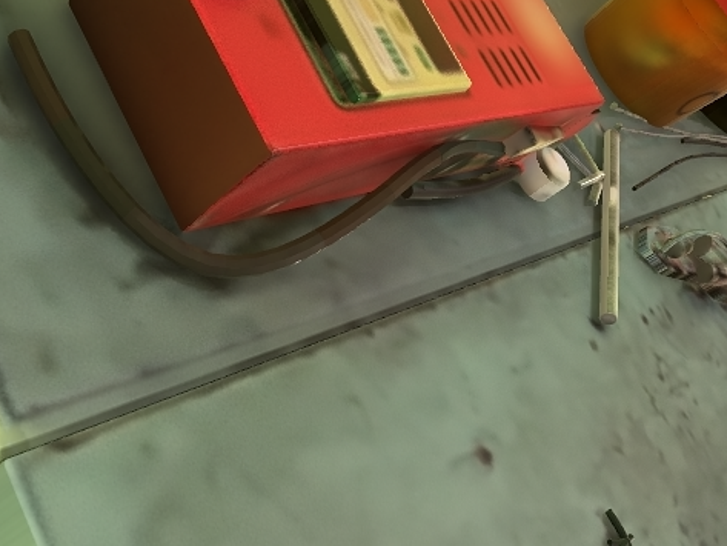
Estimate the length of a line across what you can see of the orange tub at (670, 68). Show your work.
Actual span ≈ 8.4 cm
Edges: (611, 90), (720, 7)
Apparent span = √((720 - 611)² + (90 - 7)²) = 137 px
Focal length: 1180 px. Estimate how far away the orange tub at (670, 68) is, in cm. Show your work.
Distance from the camera = focal length × actual span / apparent span = 1180 × 8.4 / 137 = 72.4 cm
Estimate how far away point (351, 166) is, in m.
0.452
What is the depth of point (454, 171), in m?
0.550
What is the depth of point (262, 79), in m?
0.407
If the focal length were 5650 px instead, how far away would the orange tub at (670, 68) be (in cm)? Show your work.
Distance from the camera = focal length × actual span / apparent span = 5650 × 8.4 / 137 = 346.4 cm
